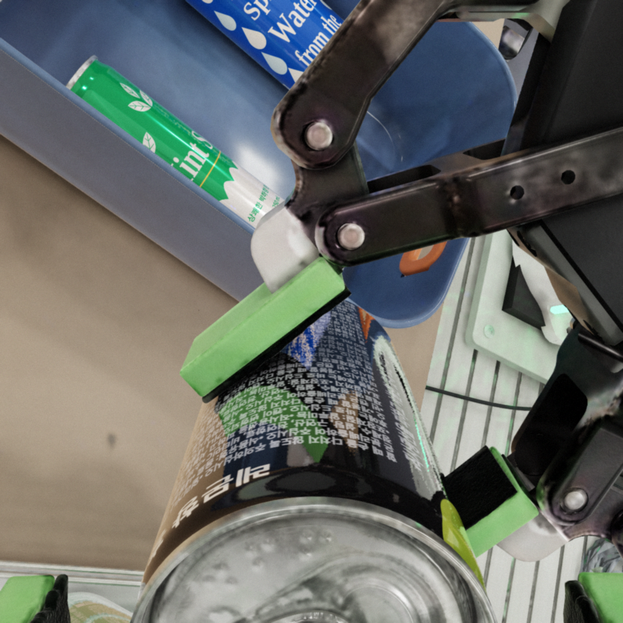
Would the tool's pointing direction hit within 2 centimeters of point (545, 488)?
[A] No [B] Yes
A
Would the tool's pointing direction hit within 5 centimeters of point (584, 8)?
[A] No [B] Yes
A
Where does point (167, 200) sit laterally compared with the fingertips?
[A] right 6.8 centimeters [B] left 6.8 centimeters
B
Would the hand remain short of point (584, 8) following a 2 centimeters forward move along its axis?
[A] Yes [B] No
A
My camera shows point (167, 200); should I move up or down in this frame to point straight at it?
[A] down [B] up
B
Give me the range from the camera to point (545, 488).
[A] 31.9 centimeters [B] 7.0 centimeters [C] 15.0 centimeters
C
